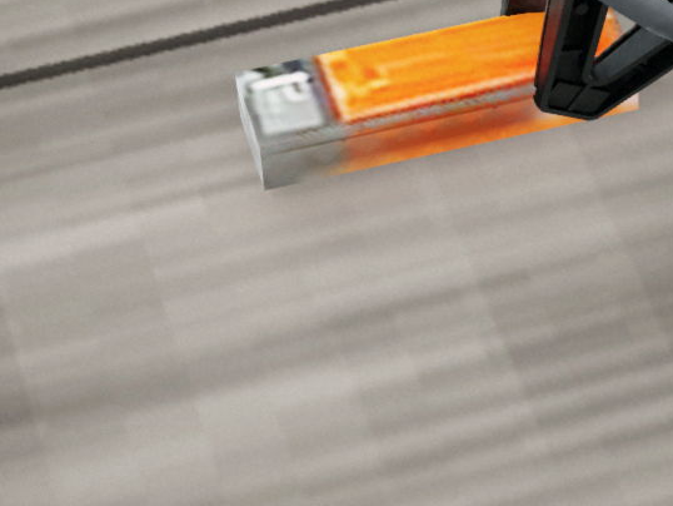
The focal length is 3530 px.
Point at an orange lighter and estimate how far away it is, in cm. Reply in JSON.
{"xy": [383, 99], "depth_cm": 69.5}
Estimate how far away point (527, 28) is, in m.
0.708
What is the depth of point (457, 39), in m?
0.706
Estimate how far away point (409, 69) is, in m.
0.701
